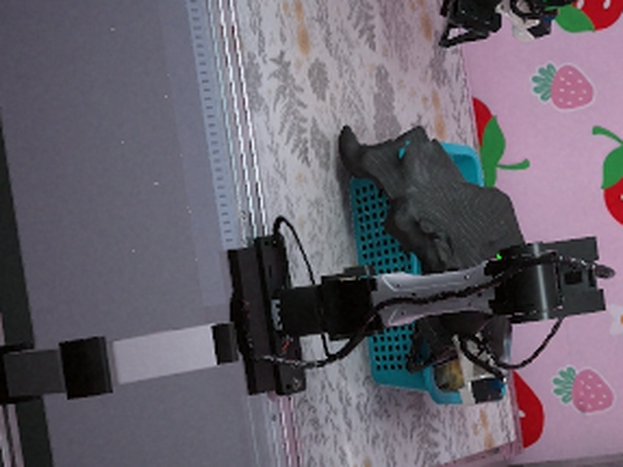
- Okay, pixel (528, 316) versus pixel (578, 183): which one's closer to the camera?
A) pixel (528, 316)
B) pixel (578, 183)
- A
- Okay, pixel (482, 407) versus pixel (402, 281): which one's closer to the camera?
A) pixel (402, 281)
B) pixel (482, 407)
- A
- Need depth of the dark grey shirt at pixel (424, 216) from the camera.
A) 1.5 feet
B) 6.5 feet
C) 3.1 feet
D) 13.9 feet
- D
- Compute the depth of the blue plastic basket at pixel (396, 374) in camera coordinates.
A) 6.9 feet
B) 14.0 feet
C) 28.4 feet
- B
